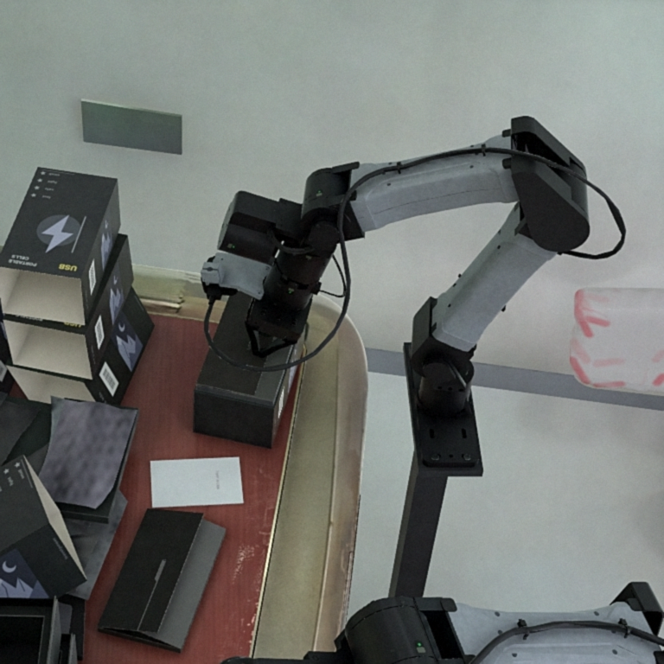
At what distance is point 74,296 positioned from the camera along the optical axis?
69.60 inches

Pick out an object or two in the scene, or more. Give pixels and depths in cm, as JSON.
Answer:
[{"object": "black retail box", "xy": [214, 424], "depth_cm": 180.7}, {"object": "grey cloth", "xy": [73, 446], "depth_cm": 170.9}, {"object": "flat black box", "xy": [149, 615], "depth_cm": 160.9}, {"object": "white paper leaflet", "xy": [201, 481], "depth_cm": 177.3}]

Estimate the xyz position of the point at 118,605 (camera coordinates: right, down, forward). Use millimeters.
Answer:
(-236, 302, 1626)

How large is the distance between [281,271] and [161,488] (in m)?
0.30

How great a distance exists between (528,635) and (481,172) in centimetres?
62.8

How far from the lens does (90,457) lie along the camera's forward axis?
169.9cm

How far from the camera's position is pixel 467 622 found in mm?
1037

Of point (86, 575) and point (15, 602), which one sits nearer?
point (15, 602)

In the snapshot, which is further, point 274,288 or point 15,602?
point 274,288

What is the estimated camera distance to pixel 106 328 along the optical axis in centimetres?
181.2

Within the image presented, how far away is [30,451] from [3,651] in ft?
0.96

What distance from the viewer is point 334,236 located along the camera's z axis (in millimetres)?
1595

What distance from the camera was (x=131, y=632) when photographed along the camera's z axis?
1.62 metres

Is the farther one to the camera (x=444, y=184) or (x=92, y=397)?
(x=92, y=397)

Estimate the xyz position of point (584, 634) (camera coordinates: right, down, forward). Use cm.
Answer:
(18.5, 22.2, 107.9)

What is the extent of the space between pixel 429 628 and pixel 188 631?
0.65 metres

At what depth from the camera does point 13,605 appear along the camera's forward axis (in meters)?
1.49

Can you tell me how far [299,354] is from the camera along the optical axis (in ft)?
6.28
